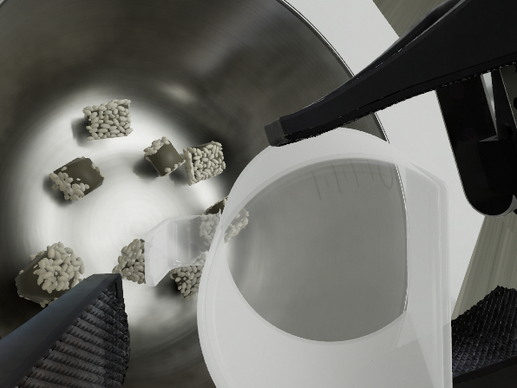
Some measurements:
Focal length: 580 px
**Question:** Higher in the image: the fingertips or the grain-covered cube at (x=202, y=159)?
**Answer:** The grain-covered cube at (x=202, y=159).

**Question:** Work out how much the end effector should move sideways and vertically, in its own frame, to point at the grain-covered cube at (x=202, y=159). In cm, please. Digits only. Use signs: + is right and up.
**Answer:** [-5.8, -4.0]

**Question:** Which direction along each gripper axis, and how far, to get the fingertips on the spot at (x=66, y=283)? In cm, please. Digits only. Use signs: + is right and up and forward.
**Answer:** [-10.3, -6.3, 10.6]

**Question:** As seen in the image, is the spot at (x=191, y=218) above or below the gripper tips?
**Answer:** Above.

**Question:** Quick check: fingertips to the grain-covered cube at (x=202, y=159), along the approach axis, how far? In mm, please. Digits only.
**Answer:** 192

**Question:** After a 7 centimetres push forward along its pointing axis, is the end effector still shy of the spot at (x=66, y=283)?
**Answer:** Yep.

